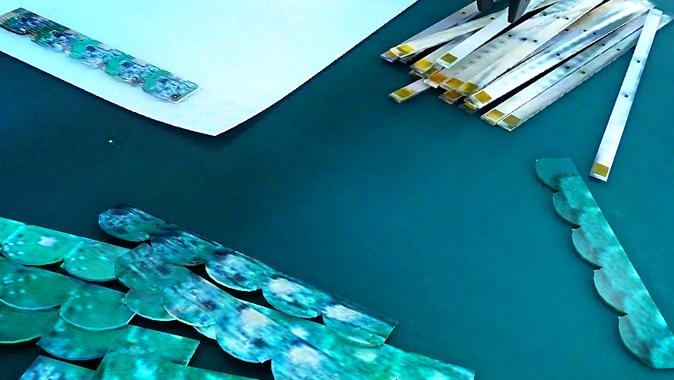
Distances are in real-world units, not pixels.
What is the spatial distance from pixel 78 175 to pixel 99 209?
0.03 metres

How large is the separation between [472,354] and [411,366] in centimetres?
2.7

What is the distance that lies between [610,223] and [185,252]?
19.8 centimetres

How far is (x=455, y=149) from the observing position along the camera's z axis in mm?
381

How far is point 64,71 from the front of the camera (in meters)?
0.40

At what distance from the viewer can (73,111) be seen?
1.233 feet

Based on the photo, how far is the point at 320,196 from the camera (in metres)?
0.34

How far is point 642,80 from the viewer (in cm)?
45.9

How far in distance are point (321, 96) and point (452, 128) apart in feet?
0.25

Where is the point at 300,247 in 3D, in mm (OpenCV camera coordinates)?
(-15, 25, 313)

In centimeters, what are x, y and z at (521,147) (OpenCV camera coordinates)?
(9.9, -2.3, 38.8)

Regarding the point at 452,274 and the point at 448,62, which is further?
the point at 448,62

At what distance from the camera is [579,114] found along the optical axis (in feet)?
1.38

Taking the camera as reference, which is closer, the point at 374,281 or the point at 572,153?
the point at 374,281

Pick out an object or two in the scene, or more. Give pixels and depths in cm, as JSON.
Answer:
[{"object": "loose green circuit board", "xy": [193, 292], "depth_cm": 28.0}, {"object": "white strip", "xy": [483, 34], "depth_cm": 46.1}, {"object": "single green board strip", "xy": [636, 328], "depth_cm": 29.0}]

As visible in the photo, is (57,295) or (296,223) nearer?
(57,295)

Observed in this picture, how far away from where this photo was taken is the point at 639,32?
0.51 metres

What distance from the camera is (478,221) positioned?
0.34 m
